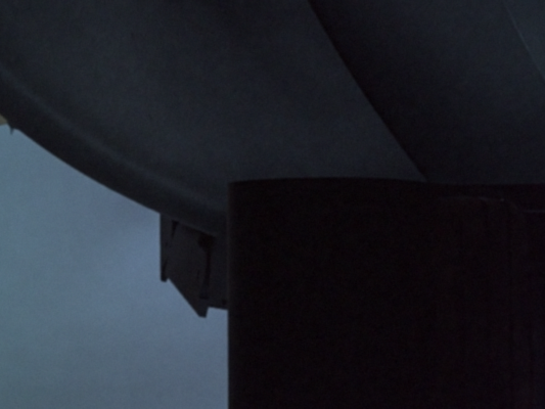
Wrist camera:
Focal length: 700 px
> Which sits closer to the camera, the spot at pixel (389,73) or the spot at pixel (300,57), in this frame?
The spot at pixel (389,73)
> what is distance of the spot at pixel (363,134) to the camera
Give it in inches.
Approx. 6.4 in
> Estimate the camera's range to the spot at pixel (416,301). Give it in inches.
Approx. 1.6 in
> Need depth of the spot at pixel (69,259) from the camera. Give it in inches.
Approx. 14.4 in
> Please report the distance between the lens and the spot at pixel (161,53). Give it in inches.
Approx. 5.5 in
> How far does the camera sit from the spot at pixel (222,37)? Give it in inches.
Approx. 5.8 in
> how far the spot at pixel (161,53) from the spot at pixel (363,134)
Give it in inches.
Approx. 2.0 in
